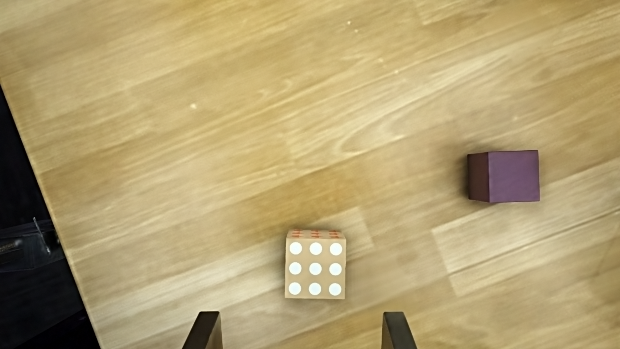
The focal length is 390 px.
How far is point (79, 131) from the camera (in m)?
0.219
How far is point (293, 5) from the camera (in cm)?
21.9
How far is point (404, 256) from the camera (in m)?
0.219
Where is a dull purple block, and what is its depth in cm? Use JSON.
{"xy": [504, 178], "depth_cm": 19.3}
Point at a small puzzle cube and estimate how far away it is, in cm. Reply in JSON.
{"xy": [317, 267], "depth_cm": 18.9}
